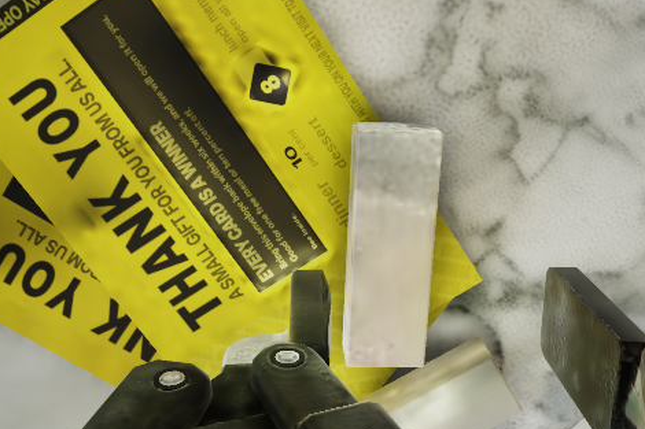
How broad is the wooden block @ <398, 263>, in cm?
2.6 cm

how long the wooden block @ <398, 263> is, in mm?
77 mm

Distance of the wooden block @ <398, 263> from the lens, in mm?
219 mm

